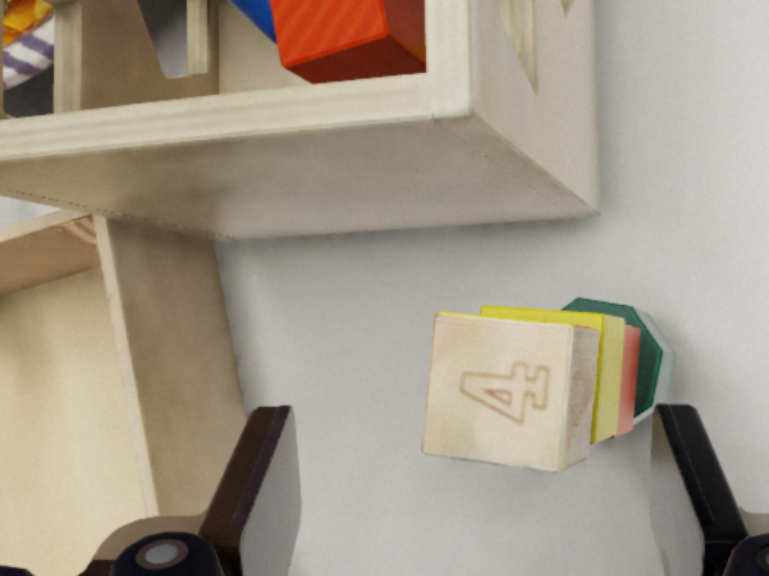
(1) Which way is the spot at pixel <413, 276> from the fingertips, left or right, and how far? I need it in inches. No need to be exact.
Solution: Roughly 1 in left.
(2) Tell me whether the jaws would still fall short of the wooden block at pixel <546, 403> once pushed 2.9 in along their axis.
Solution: no
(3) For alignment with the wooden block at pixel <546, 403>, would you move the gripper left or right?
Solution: From what I can see, right.
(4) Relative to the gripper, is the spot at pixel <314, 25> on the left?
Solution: yes
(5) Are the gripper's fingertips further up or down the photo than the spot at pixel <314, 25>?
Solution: The gripper's fingertips are further down in the photo.
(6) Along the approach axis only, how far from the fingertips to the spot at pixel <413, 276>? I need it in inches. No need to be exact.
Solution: 7 in or so.
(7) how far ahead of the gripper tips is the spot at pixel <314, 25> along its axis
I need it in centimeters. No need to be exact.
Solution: Still 11 cm.
